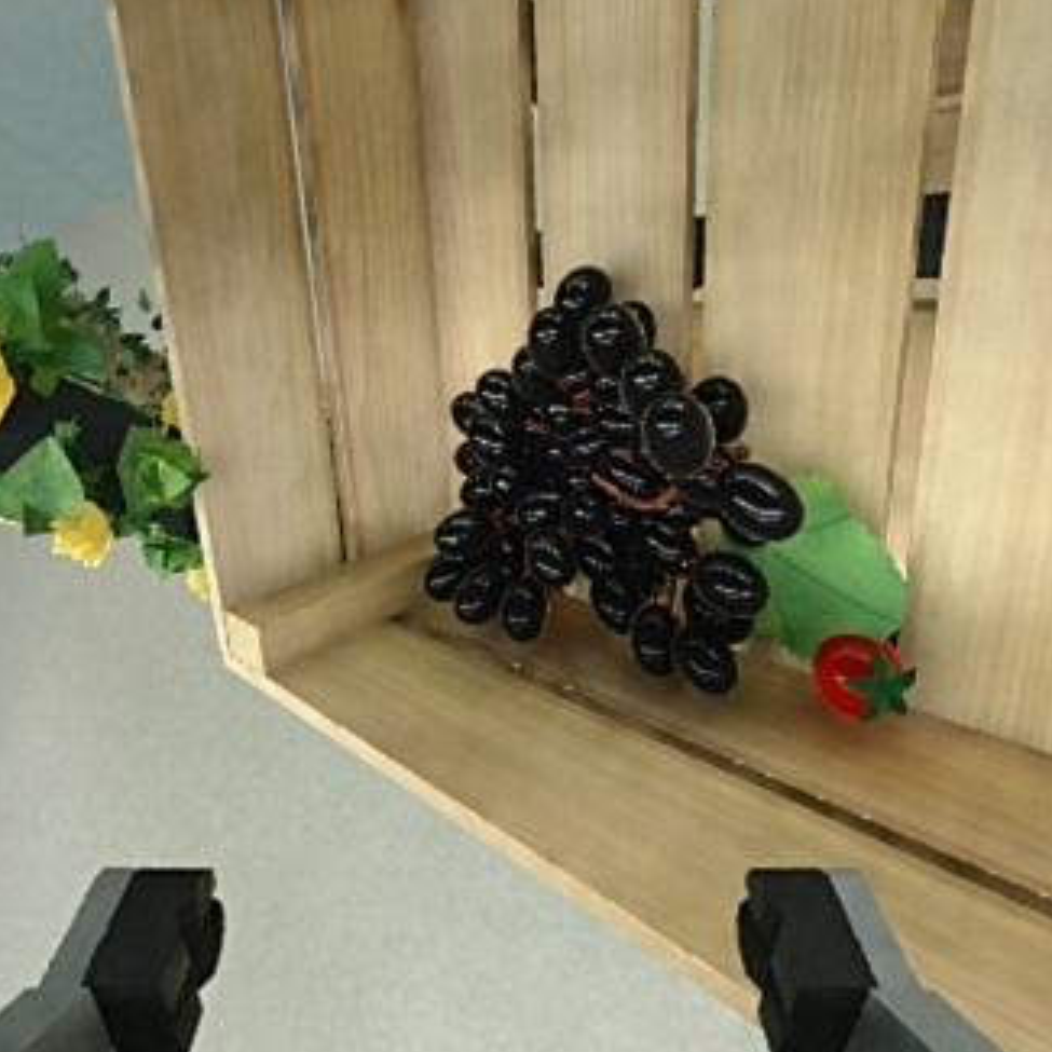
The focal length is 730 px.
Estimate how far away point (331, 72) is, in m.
0.296
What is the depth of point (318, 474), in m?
0.322
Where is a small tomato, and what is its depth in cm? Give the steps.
Position in the image: (849, 684)
Endpoints: (864, 635), (864, 721)
Size in the image = 721 - 635 = 86 px
Actual size ≈ 2.6 cm
Depth = focal length * actual size / size in the image = 730 * 2.6 / 86 = 22.1 cm
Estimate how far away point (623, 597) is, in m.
0.272
